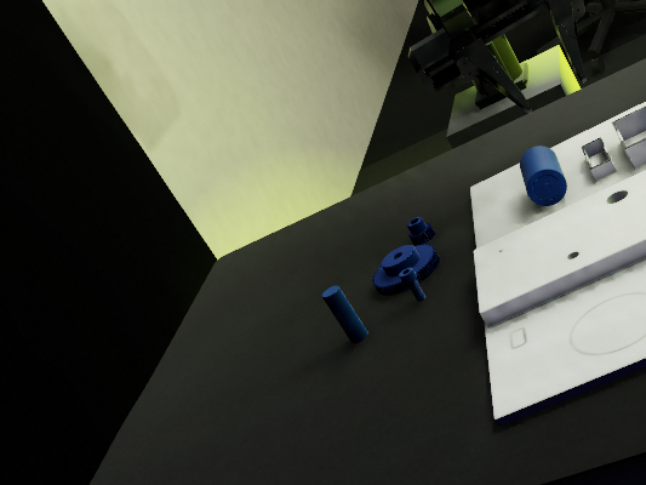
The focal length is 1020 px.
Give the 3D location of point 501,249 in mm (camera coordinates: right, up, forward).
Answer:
(139, -5, 799)

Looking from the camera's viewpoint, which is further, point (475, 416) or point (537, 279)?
point (537, 279)

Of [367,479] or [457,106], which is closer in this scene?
[367,479]

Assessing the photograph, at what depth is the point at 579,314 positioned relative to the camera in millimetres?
685

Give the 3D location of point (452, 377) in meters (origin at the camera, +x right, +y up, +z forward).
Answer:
(0.091, -0.095, 0.716)

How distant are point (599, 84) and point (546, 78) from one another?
0.387 feet

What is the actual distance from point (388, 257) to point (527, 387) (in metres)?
0.278

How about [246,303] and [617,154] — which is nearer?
[617,154]

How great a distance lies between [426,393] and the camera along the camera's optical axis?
0.717 meters

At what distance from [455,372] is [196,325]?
1.391 ft

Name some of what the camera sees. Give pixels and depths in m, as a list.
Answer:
- thick blue cylinder (547,190): 0.844 m

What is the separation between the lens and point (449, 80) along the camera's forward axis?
0.937 m

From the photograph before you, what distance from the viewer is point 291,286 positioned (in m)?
1.027

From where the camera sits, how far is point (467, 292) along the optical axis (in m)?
0.813

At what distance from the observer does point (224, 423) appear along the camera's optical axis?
845mm

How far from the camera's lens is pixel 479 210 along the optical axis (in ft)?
3.023

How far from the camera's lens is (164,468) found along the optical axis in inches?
32.87

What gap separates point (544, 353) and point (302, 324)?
0.312 m
